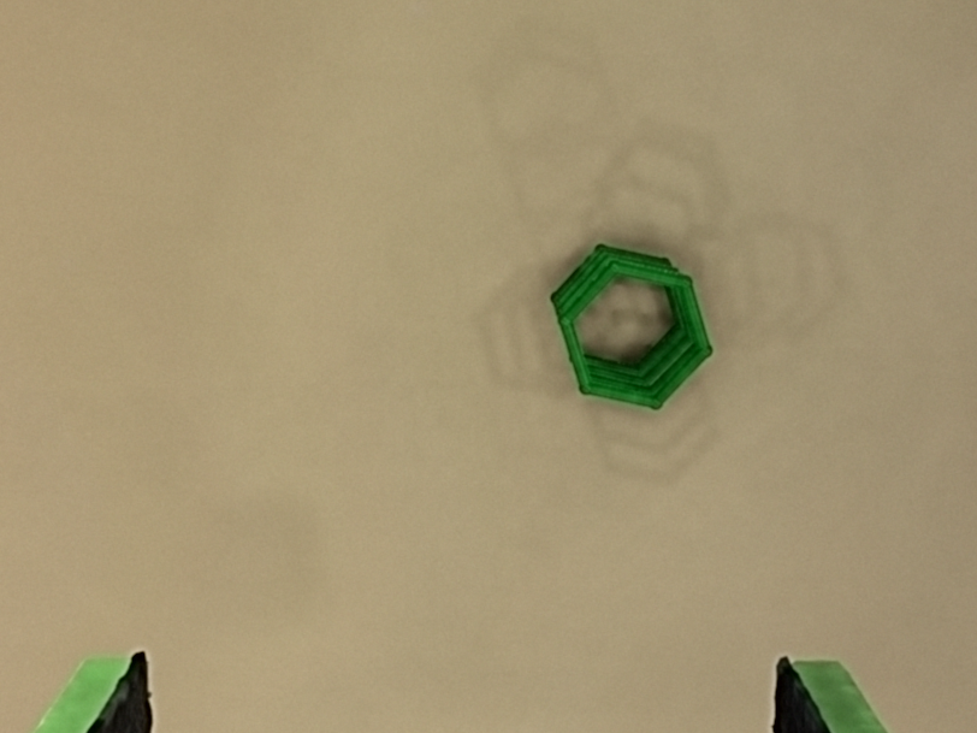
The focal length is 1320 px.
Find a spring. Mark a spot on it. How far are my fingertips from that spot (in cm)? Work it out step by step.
Where the fingertips would meet: at (465, 682), depth ≈ 19.5 cm
Spring: at (574, 299), depth ≈ 32.2 cm
Ahead = object depth − fingertip depth = 32.2 − 19.5 = 12.7 cm
Right of the fingertips ≈ 2.4 cm
Down from the fingertips ≈ -6.2 cm
Total distance = √(ahead² + right² + down²) = √(12.7² + 2.4² + (-6.2)²) = 14.3 cm
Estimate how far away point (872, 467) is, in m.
0.357
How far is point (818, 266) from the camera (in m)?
0.347
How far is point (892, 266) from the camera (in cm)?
34.7
